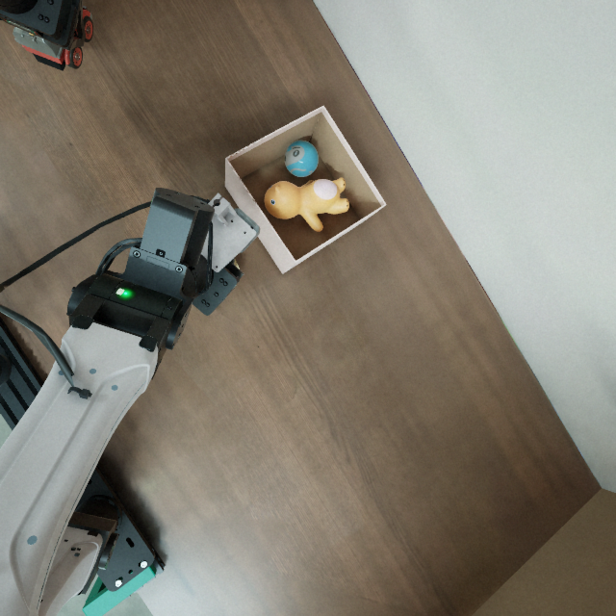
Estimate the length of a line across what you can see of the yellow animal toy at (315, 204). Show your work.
True span ≈ 13.6 cm
Opposite edges: (266, 208), (349, 203)
Span in the image = sqrt((349 - 266)^2 + (208 - 203)^2) = 83 px
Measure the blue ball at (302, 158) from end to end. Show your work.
True span ≈ 5.8 cm
Opposite edges: (284, 158), (318, 158)
Span in the image = 318 - 284 = 34 px
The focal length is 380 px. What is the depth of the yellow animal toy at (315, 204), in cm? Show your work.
Distance = focal length * true span / span in the image = 380 * 13.6 / 83 = 62.3 cm
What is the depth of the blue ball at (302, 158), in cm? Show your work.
Distance = focal length * true span / span in the image = 380 * 5.8 / 34 = 64.8 cm
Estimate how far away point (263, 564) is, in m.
0.614
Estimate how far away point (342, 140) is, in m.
0.603
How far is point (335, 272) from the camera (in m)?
0.684
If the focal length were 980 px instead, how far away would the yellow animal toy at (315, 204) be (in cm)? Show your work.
Distance = focal length * true span / span in the image = 980 * 13.6 / 83 = 160.6 cm
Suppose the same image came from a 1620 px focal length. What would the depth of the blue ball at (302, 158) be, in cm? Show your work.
Distance = focal length * true span / span in the image = 1620 * 5.8 / 34 = 276.4 cm
